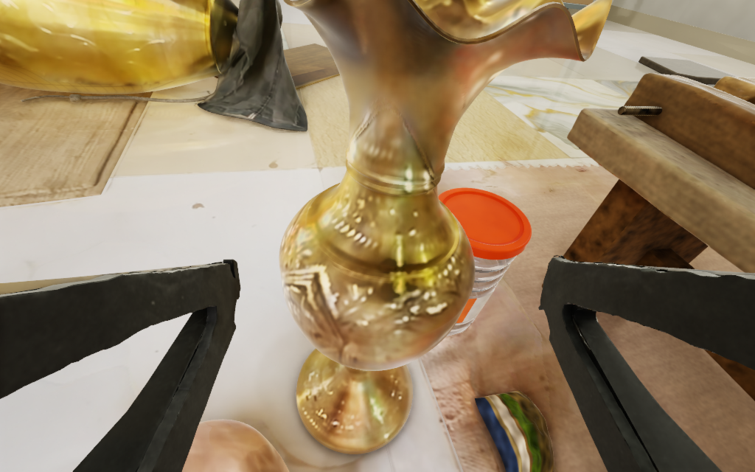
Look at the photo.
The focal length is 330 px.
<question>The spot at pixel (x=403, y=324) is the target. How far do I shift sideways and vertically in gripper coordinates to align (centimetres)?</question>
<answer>right: 0.9 / down: 5.2</answer>
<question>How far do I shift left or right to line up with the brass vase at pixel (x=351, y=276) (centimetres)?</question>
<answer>left: 1.5</answer>
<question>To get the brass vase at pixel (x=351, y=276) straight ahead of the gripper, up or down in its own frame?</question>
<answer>down</answer>
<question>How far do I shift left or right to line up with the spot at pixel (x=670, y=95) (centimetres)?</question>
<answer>right: 27.3</answer>
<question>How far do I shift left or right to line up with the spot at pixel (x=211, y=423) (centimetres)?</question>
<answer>left: 13.0</answer>
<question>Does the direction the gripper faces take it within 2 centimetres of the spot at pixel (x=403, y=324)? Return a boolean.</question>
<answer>False</answer>
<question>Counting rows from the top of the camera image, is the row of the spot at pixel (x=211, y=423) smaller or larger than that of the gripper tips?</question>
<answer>Larger</answer>
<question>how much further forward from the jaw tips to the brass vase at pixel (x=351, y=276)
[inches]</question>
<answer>2.2</answer>
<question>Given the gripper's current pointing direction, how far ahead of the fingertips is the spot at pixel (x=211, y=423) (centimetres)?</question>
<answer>10.0</answer>
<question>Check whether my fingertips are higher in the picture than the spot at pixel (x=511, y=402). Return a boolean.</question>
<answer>True</answer>
